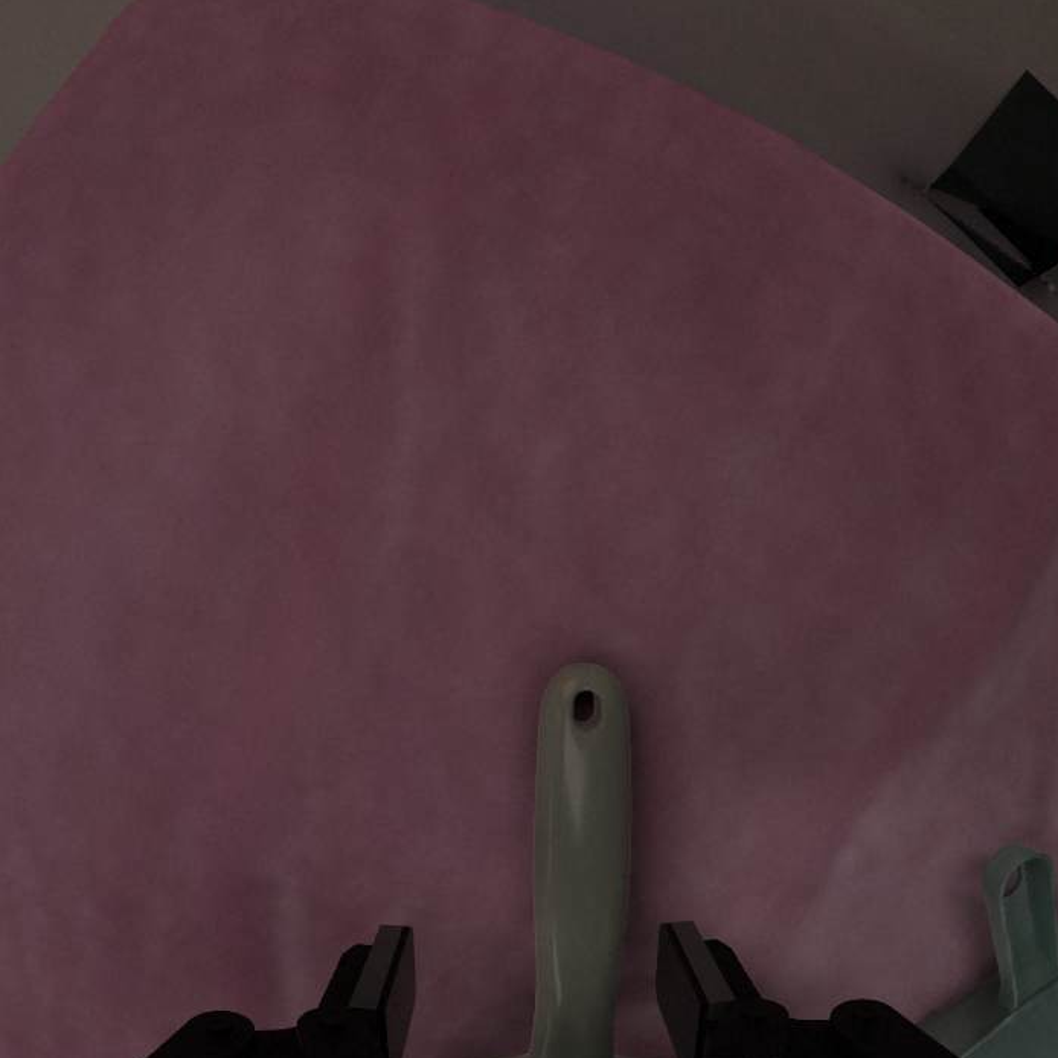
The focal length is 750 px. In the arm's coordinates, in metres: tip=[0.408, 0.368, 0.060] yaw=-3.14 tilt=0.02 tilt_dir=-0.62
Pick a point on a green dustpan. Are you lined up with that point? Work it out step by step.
Green dustpan: at (1041, 990)
Going straight down, the gripper lands at: (534, 898)
Offset right in the image ≈ 0.175 m
Offset up in the image ≈ -0.063 m
Image right, in the arm's axes = (cos(yaw), sin(yaw)) = (cos(-3.14), sin(-3.14)) = (-1.000, -0.002)
Image up, in the arm's axes = (-sin(yaw), cos(yaw)) = (0.002, -1.000)
Move = offset right × image right + offset up × image up = 0.175 × (-1.000, -0.002) + (-0.063) × (0.002, -1.000) = (-0.175, 0.063) m
Target = tip + move = (0.408, 0.368) + (-0.175, 0.063) = (0.233, 0.431) m
Length of the move = √((-0.175)² + 0.063²) = 0.186 m
Lined up (within 0.02 m)? 0.186 ≥ 0.02, so no
